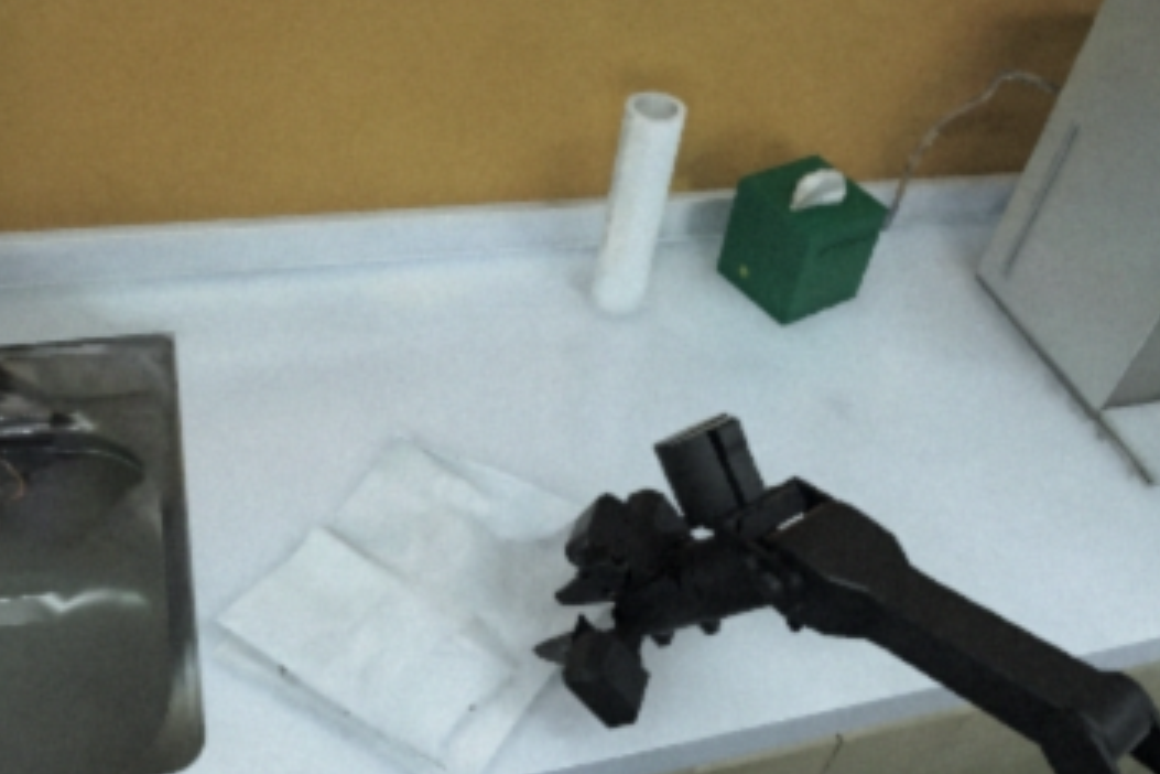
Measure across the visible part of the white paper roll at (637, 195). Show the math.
Real size ~ 22.1 cm
Opposite edges: (614, 314), (658, 92)
Apparent size = sqrt((658 - 614)**2 + (314 - 92)**2) = 226 px
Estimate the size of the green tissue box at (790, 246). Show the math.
Real size ~ 15.7 cm
Opposite edges: (750, 300), (844, 175)
Apparent size = sqrt((844 - 750)**2 + (300 - 175)**2) = 156 px
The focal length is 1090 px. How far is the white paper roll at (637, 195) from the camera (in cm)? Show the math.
Distance from the camera = focal length * real size / apparent size = 1090 * 22.1 / 226 = 106.6 cm
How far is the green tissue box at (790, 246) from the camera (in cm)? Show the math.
Distance from the camera = focal length * real size / apparent size = 1090 * 15.7 / 156 = 109.7 cm
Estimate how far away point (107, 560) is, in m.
1.04
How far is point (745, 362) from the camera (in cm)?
110.4
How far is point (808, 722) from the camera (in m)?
0.85
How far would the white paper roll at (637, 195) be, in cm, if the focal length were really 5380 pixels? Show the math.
Distance from the camera = focal length * real size / apparent size = 5380 * 22.1 / 226 = 526.1 cm
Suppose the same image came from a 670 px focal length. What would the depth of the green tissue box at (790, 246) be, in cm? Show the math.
Distance from the camera = focal length * real size / apparent size = 670 * 15.7 / 156 = 67.4 cm
